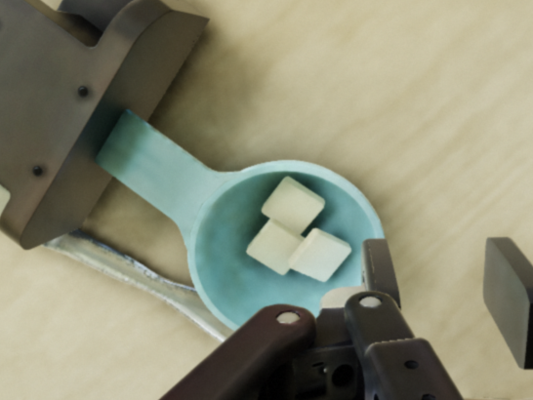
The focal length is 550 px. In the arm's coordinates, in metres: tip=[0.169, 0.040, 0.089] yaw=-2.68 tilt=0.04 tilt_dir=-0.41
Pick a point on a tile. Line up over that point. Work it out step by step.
Tile: at (271, 253)
Going straight down, the gripper lands at: (414, 208)
Error right in the picture ~ -0.057 m
Error up in the picture ~ -0.014 m
Picture right, in the arm's axes = (cos(yaw), sin(yaw)) = (cos(-2.68), sin(-2.68)) = (-0.895, -0.445)
Picture up, in the arm's axes = (-sin(yaw), cos(yaw)) = (0.445, -0.895)
Move = error right * picture right + error up * picture up = -0.057 * (-0.895, -0.445) + (-0.014) * (0.445, -0.895) = (0.045, 0.038) m
Goal = tip + move = (0.169, 0.040) + (0.045, 0.038) = (0.214, 0.078) m
Length of the move = sqrt(0.045**2 + 0.038**2) = 0.059 m
Lined up before the move (within 0.02 m)? 0.059 >= 0.02, so no
